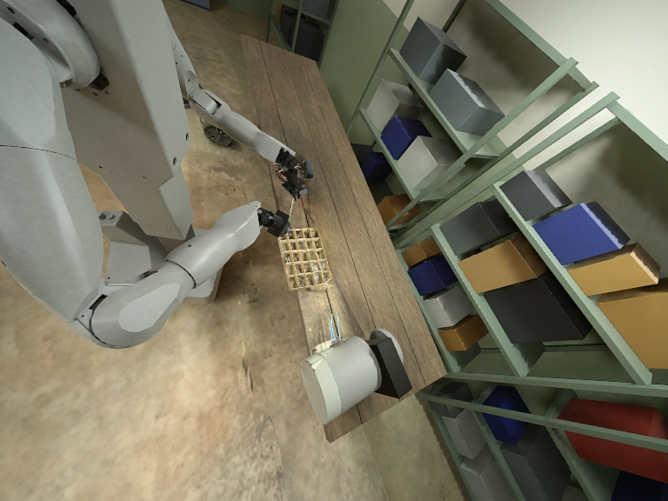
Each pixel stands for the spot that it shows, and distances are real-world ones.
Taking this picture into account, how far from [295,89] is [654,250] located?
2.408 m

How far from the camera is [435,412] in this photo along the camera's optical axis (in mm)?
1704

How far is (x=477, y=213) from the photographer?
1.204 meters

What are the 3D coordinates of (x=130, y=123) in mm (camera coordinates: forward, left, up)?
(494, 495, 307)

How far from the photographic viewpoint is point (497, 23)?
1229 millimetres

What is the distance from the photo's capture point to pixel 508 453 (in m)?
1.286

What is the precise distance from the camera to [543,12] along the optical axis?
107.5 centimetres

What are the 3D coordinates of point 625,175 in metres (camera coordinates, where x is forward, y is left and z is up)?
(0.958, -1.375, 0.355)

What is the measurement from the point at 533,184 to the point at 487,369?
4.909 feet

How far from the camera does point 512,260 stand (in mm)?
1080

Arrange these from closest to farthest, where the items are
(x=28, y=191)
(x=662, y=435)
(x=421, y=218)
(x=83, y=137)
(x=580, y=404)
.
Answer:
(x=28, y=191) < (x=83, y=137) < (x=662, y=435) < (x=580, y=404) < (x=421, y=218)

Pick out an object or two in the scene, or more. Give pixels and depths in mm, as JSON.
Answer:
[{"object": "beige parts tray", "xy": [317, 254], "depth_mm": 1105}, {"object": "large off-white cylinder", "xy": [337, 381], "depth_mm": 672}]

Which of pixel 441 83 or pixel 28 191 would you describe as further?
pixel 441 83

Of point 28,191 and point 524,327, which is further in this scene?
point 524,327

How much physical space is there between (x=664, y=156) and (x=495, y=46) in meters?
1.132

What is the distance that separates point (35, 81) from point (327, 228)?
1004 millimetres

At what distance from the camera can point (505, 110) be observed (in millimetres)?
1272

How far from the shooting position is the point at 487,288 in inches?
47.68
